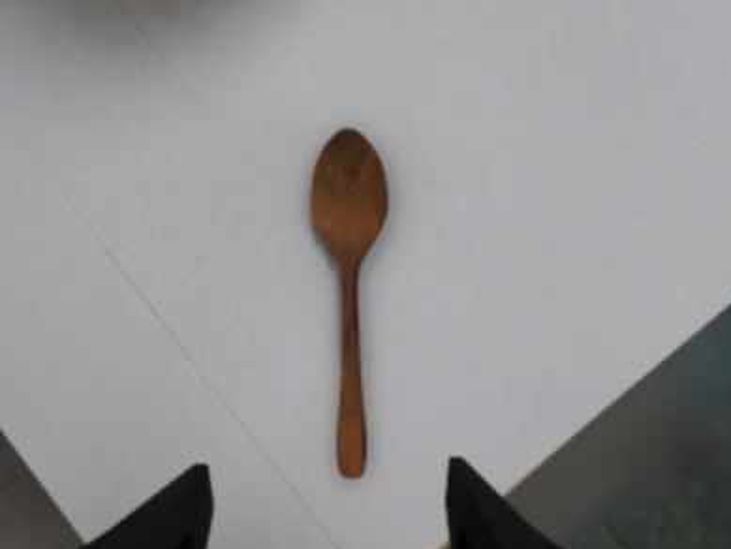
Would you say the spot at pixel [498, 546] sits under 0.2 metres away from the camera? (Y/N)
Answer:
Y
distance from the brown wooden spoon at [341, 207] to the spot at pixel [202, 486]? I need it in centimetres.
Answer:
About 20.3 centimetres apart.
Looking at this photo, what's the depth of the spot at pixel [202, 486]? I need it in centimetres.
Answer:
Its depth is about 11.4 centimetres.
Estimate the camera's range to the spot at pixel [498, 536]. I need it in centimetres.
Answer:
Somewhere near 8.0 centimetres.
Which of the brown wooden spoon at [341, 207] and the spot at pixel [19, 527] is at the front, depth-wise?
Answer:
The brown wooden spoon at [341, 207] is nearer the lens.
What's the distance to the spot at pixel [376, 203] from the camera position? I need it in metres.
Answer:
About 0.292 metres from the camera.
